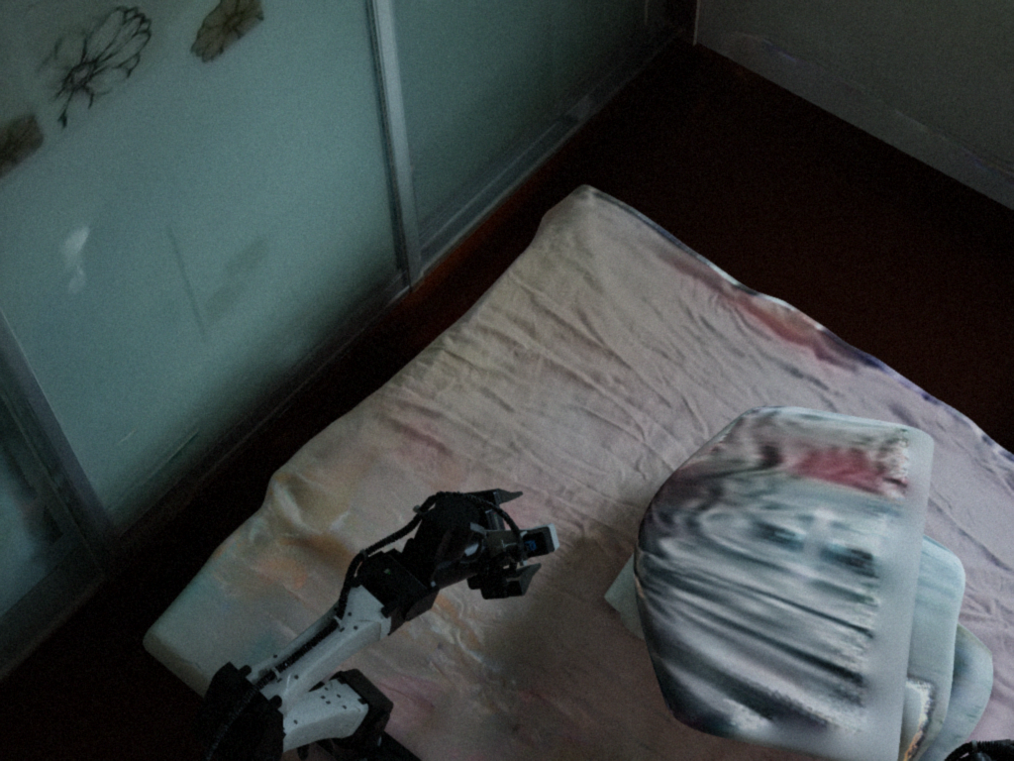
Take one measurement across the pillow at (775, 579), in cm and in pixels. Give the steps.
Physical span ≈ 37.8 cm
Edges: (632, 562), (915, 596)
Span in pixels = √((915 − 632)² + (596 − 562)²) = 285 px
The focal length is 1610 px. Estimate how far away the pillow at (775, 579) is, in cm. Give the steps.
Depth = focal length × physical span ÷ span in pixels = 1610 × 37.8 ÷ 285 = 213.5 cm
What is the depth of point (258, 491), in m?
2.873
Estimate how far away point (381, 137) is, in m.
2.693
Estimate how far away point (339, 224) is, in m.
2.740
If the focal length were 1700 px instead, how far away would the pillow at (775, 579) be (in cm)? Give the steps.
Depth = focal length × physical span ÷ span in pixels = 1700 × 37.8 ÷ 285 = 225.5 cm
